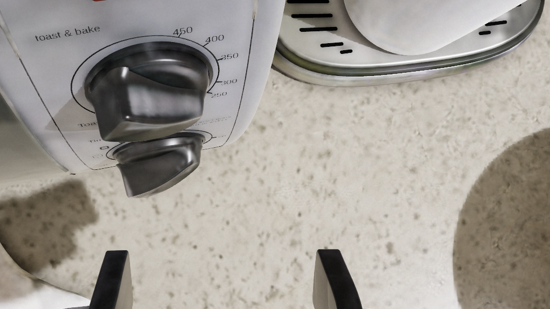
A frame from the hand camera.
How far off is the point at column 329, row 40 from the fingertips in each gripper direction?
A) 6.0 cm right, 4.6 cm down, 14.6 cm forward B) 6.0 cm left, 4.6 cm up, 14.6 cm forward C) 6.0 cm left, 4.6 cm down, 14.6 cm forward D) 6.0 cm right, 4.6 cm up, 14.6 cm forward
Answer:
D)
What lateral offset separates the point at column 460, row 244 from the gripper's fingertips?
A) 13.8 cm left B) 13.8 cm right
Answer:
B)
Along the gripper's forward direction, how far do the fingertips have left to the point at column 460, row 244?
A) 17.7 cm B) 28.5 cm C) 11.0 cm
Answer:
C)
